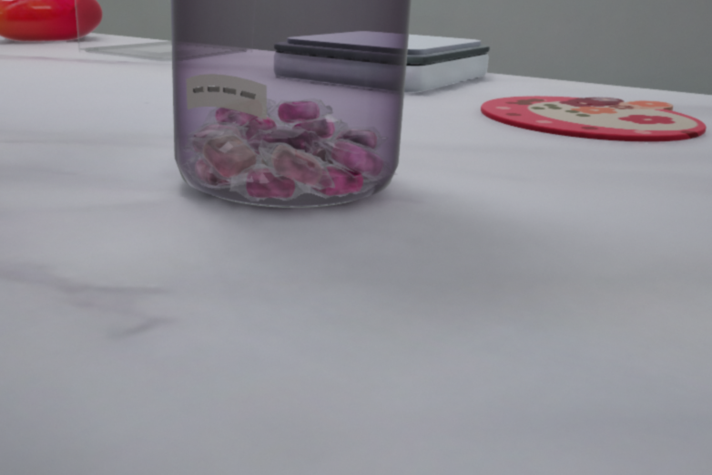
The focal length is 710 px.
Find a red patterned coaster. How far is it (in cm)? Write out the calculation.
Position in the image: (511, 109)
Endpoints: (480, 110), (705, 125)
Apparent size = √((705 − 480)² + (125 − 110)²) = 225 px
Actual size ≈ 11.4 cm
Distance from the camera = focal length × actual size / apparent size = 710 × 11.4 / 225 = 36.0 cm
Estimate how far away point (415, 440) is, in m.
0.11
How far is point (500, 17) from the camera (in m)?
1.35
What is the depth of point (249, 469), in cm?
10.6
